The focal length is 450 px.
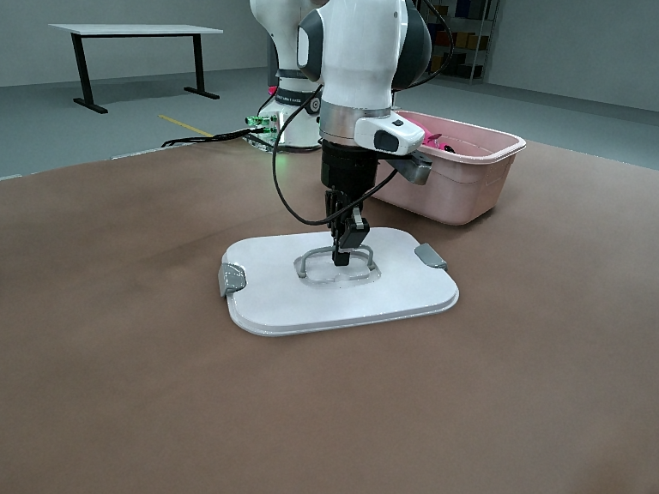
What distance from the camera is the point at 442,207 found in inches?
32.90

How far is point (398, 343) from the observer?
0.553 meters

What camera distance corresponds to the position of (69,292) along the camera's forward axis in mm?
607

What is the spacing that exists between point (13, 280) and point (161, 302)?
0.220 metres

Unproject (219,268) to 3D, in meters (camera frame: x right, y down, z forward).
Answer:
(-0.168, 0.032, 0.680)

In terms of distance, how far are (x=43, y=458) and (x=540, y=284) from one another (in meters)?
0.663

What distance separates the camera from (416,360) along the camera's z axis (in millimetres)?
529

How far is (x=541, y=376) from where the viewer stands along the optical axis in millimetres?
518

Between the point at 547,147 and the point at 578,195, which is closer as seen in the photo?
the point at 578,195

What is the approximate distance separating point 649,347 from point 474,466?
0.330 m

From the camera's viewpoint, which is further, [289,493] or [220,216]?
[220,216]

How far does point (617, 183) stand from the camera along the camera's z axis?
3.685 feet

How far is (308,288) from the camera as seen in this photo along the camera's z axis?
624 mm

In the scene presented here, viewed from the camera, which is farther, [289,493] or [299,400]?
[299,400]

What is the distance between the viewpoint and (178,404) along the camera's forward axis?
454mm

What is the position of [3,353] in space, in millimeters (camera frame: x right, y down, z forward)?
(-366, 120, 501)

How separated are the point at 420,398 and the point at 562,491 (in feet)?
0.482

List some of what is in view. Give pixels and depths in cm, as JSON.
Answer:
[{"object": "white box lid", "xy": [262, 285], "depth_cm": 62.3}]
